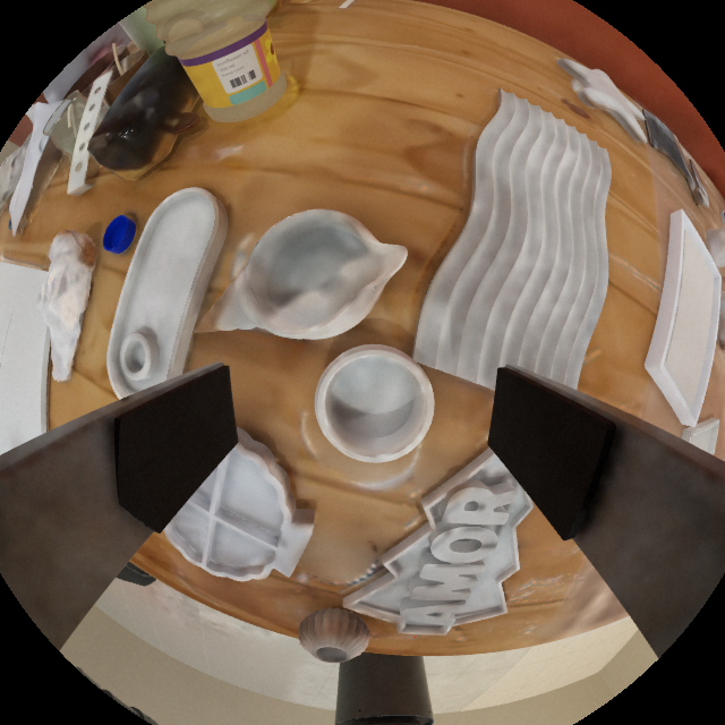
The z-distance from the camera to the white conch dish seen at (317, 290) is 0.155 m.
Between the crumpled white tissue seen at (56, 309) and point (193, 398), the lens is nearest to point (193, 398).
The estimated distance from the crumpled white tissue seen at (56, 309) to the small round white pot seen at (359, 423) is 0.263 m.
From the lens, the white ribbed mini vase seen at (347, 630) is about 0.138 m away.
